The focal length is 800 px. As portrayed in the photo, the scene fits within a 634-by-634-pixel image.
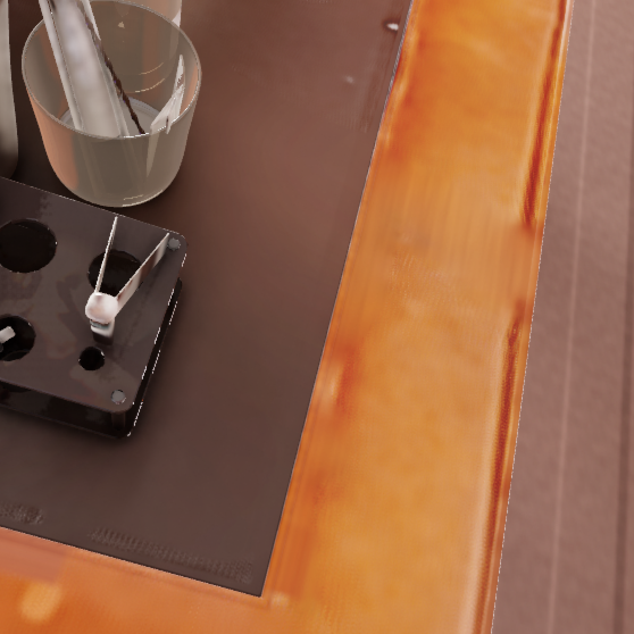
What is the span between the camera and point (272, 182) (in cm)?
60.0

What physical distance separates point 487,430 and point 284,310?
16.3 cm

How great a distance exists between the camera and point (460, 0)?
70.6cm

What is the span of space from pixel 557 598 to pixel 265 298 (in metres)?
0.835

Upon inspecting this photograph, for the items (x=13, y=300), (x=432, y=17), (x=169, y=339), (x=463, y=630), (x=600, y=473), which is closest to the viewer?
(x=13, y=300)

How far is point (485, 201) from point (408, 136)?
0.080 metres

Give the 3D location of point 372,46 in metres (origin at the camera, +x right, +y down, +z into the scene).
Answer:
(0.046, -0.224, 0.665)

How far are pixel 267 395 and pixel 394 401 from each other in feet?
0.286

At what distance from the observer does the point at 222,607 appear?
1.539ft

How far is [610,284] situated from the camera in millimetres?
1408

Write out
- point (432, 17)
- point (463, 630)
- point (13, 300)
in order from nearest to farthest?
point (13, 300), point (463, 630), point (432, 17)

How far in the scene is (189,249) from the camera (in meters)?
0.564

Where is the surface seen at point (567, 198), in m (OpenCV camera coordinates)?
(0.457, -0.217, 1.465)

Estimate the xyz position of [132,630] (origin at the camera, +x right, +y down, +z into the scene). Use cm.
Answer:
(-10.5, 17.8, 45.4)

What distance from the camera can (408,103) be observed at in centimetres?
64.8

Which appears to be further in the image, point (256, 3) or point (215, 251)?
point (256, 3)

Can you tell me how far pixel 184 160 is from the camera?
59.2 centimetres

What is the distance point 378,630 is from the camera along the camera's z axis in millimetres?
483

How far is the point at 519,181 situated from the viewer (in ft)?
2.106

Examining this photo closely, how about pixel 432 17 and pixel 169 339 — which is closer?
pixel 169 339

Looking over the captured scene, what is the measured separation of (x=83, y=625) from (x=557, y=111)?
532 millimetres

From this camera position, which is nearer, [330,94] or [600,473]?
[330,94]

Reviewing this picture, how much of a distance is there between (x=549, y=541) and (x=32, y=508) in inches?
36.27
